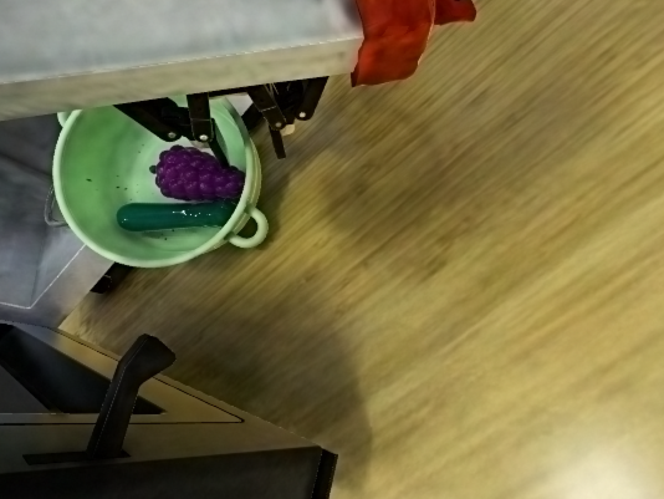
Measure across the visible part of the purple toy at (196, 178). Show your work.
Real size: about 4.2 cm
Edges: (193, 200), (201, 150)
Apparent size = sqrt((201 - 193)^2 + (200 - 150)^2) = 51 px
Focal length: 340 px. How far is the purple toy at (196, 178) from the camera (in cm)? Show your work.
Distance = focal length * real size / apparent size = 340 * 4.2 / 51 = 28.0 cm
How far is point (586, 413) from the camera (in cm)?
13.7
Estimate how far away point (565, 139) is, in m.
0.189
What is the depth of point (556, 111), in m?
0.198
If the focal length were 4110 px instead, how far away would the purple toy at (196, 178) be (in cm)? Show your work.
Distance = focal length * real size / apparent size = 4110 * 4.2 / 51 = 338.5 cm
